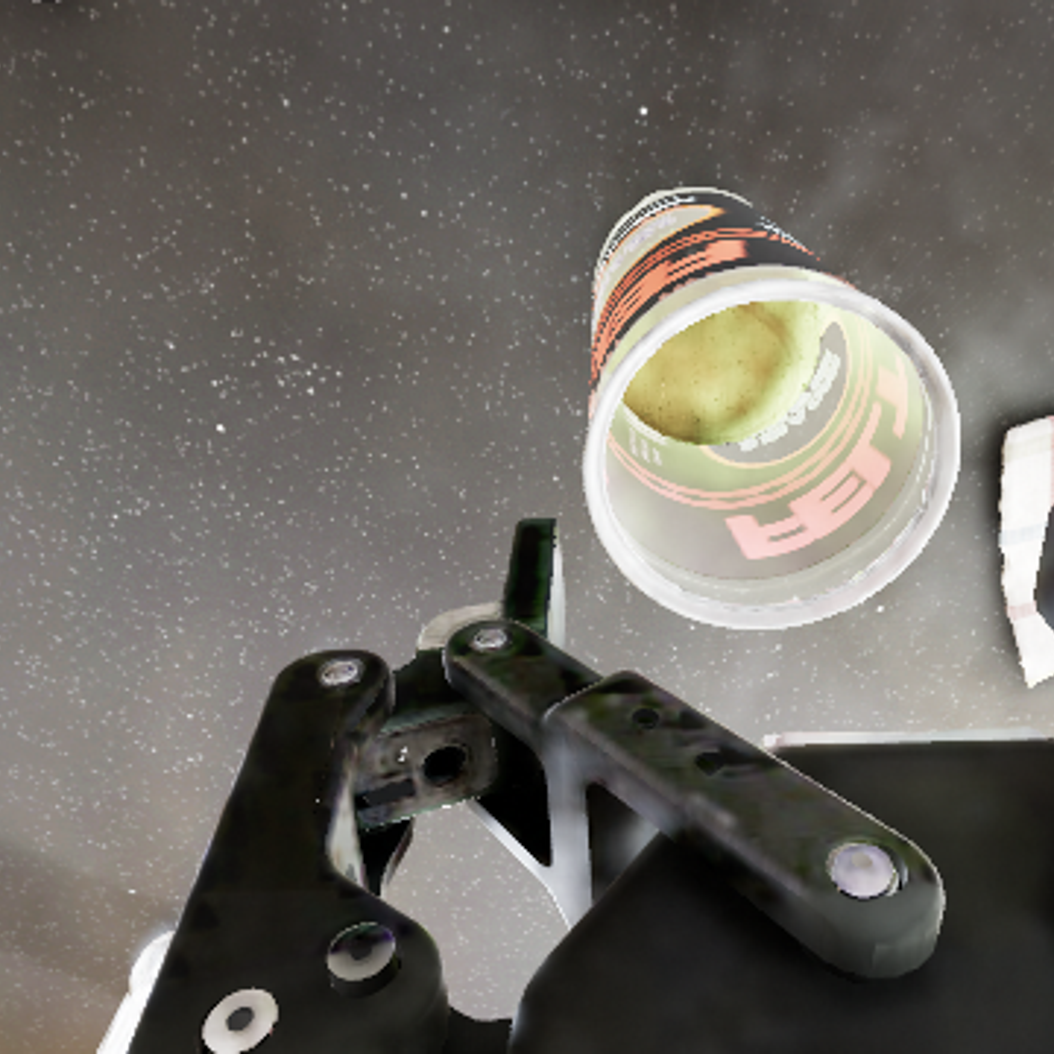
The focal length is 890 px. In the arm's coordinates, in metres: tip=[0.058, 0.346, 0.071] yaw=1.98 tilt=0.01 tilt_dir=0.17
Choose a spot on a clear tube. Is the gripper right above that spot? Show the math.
Clear tube: at (712, 540)
Spot straight below the gripper: (726, 390)
Error right in the picture ≈ -0.007 m
Error up in the picture ≈ -0.030 m
Picture right, in the arm's axes = (cos(yaw), sin(yaw)) = (cos(1.98), sin(1.98)) = (-0.398, 0.917)
Picture up, in the arm's axes = (-sin(yaw), cos(yaw)) = (-0.917, -0.398)
Move = error right × picture right + error up × picture up = -0.007 × (-0.398, 0.917) + (-0.030) × (-0.917, -0.398) = (0.030, 0.006) m
New position = tip + move = (0.058, 0.346) + (0.030, 0.006) = (0.088, 0.352) m
Distance to move = √(0.030² + 0.006²) = 0.031 m
Lined up (within 0.02 m)? 0.031 ≥ 0.02, so no
